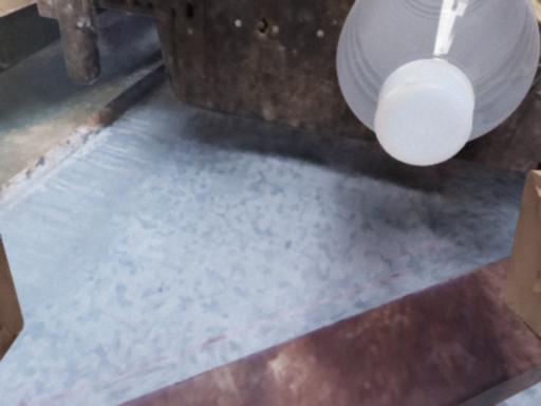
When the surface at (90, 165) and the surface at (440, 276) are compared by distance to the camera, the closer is the surface at (440, 276).
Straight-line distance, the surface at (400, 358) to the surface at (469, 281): 10 centimeters.
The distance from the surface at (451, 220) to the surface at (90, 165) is 39 centimeters.
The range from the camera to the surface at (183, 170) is 52 centimeters.
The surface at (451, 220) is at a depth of 48 centimeters.
